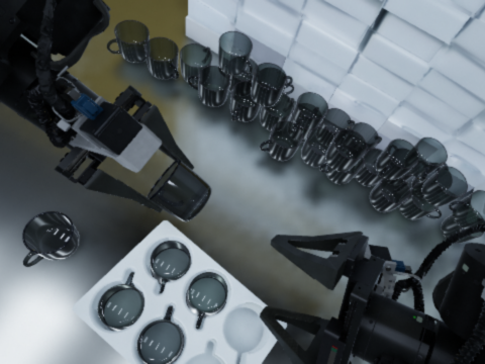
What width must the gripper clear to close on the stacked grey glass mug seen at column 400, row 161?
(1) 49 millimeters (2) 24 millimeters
(1)
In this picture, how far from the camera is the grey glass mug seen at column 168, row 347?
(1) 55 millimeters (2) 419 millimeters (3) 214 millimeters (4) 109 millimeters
(2)
